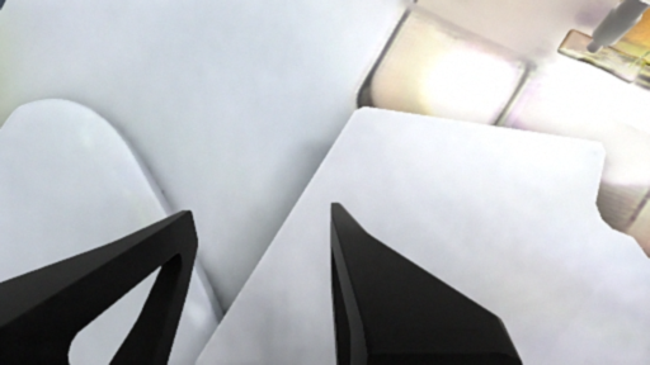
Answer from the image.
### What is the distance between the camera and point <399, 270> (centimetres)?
Approximately 6.8 cm

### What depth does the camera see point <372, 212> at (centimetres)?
Approximately 16.2 cm

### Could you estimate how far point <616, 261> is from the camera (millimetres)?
Approximately 148 mm

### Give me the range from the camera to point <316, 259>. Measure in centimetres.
Approximately 16.6 cm

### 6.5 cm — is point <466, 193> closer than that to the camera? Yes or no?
No

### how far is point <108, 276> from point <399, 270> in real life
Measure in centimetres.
Approximately 5.8 cm

